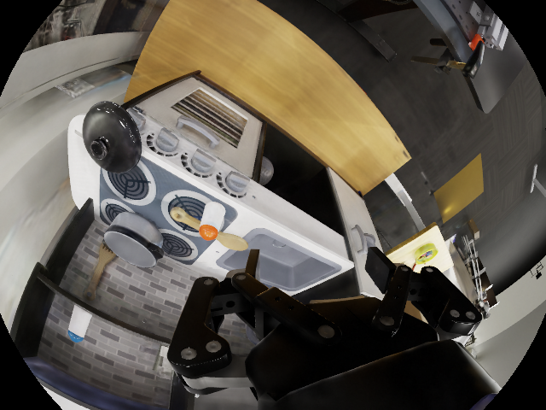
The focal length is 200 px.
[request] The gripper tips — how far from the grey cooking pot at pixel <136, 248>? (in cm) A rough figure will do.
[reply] 42
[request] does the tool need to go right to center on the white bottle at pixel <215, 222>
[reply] no
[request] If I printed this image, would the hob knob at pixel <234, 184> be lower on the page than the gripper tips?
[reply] no
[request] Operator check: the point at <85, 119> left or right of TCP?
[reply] left
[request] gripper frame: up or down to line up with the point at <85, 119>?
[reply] up
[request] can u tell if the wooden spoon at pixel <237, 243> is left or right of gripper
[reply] left
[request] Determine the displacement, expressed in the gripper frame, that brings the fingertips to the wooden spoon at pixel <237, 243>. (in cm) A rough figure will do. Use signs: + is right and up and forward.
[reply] (-10, -8, 19)
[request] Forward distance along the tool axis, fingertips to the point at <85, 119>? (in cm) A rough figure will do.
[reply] 5
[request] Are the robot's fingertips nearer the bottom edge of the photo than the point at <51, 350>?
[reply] no
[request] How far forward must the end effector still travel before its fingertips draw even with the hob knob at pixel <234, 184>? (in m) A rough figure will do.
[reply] 0.18
